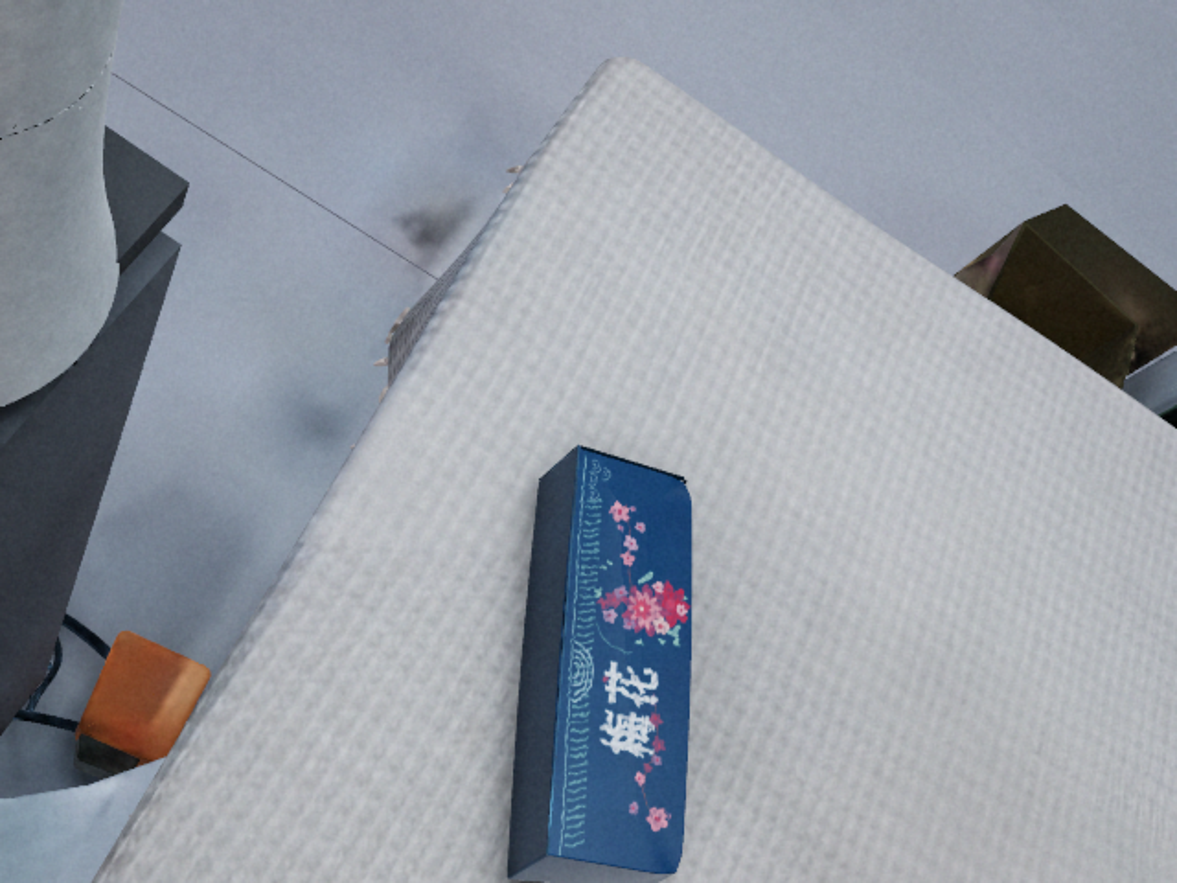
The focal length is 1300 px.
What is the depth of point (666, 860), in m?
0.47
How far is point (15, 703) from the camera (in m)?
1.03
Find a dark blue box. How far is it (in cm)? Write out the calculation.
Location: (600, 659)
Endpoints: (520, 661), (691, 672)
Apparent size = sqrt((691 - 520)^2 + (672 - 661)^2) = 171 px
Physical size: about 6.7 cm
Distance from the camera = focal length * physical size / apparent size = 1300 * 6.7 / 171 = 50.9 cm
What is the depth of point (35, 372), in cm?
46.2
